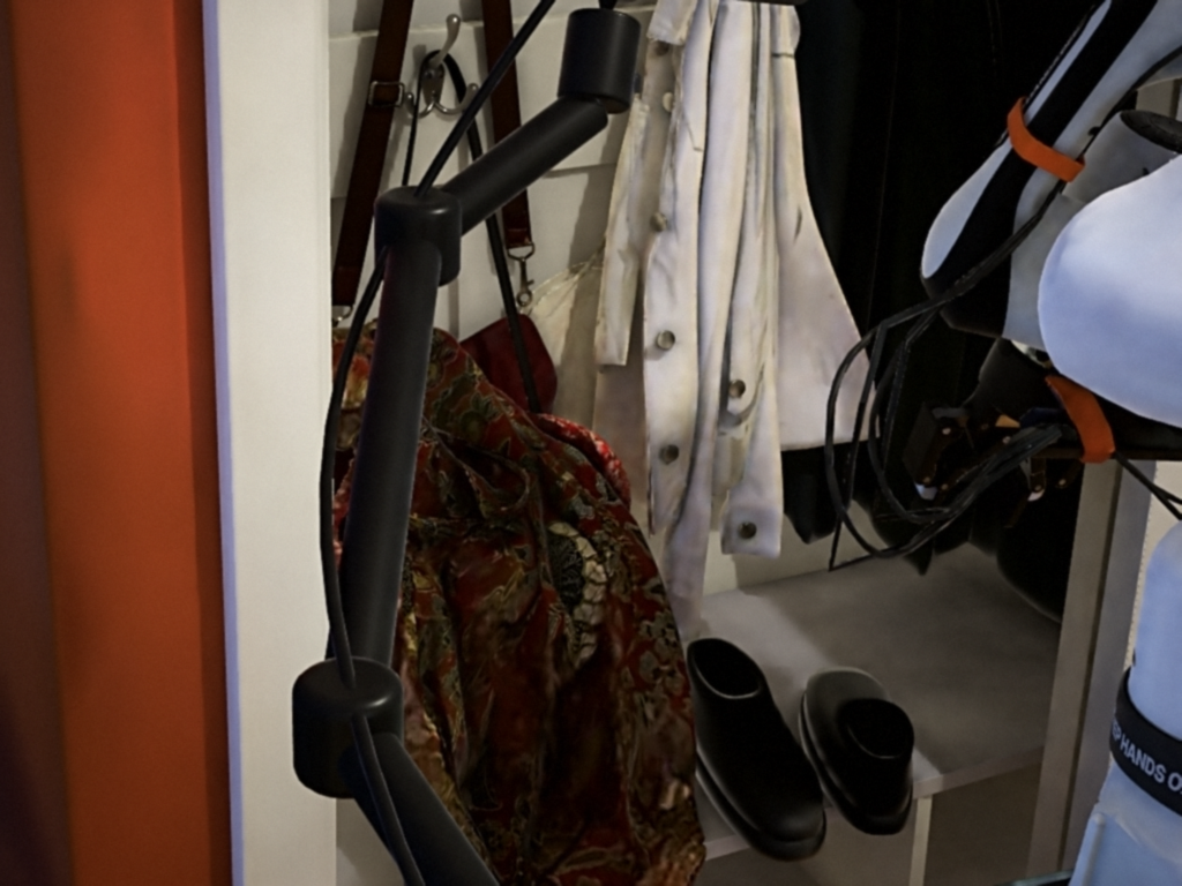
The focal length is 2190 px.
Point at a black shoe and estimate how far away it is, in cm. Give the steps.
Pixel: (750, 776)
Edges: (697, 779), (789, 729)
Span in the image = √((789 − 697)² + (779 − 729)²) = 105 px
Physical span ≈ 9.3 cm
Distance from the camera = focal length × physical span ÷ span in the image = 2190 × 9.3 ÷ 105 = 194.0 cm
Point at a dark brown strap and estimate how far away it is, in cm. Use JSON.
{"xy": [380, 133], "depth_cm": 183.5}
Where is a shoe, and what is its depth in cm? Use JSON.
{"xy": [851, 764], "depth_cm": 189.4}
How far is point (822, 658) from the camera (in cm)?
215.7
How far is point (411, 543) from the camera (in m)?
1.784
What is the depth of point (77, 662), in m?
1.257
